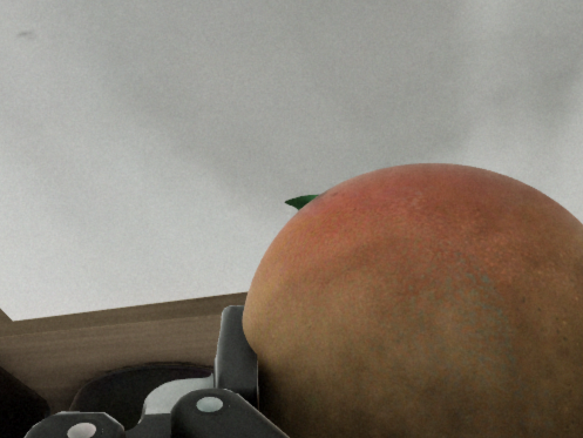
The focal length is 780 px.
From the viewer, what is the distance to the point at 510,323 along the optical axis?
120 mm

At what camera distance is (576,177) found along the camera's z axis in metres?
0.25

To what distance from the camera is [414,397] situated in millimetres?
118

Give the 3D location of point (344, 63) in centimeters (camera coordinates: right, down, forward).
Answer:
(1.4, -4.0, 20.7)

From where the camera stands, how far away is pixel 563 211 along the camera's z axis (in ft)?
0.46

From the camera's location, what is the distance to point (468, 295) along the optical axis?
0.12m

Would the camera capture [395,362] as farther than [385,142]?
No

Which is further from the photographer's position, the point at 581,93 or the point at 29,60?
the point at 581,93

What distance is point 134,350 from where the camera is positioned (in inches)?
19.74

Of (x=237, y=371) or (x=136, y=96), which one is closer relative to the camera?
(x=237, y=371)

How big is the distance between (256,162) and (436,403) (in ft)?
0.43

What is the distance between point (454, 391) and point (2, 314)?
0.43 m

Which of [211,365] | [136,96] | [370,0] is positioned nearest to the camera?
[370,0]

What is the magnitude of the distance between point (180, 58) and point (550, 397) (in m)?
0.13

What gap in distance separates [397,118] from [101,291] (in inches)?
5.32

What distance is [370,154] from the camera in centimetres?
23.7

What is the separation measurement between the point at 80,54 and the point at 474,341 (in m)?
0.13

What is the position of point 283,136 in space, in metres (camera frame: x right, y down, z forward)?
(-0.002, -0.024, 0.228)

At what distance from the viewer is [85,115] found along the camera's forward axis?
0.712 ft

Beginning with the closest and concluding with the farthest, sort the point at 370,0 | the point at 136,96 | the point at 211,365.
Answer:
the point at 370,0 < the point at 136,96 < the point at 211,365

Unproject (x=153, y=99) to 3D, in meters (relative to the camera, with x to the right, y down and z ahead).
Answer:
(-0.038, -0.033, 0.213)

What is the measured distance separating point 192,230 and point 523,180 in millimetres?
109

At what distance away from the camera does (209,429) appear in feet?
0.36
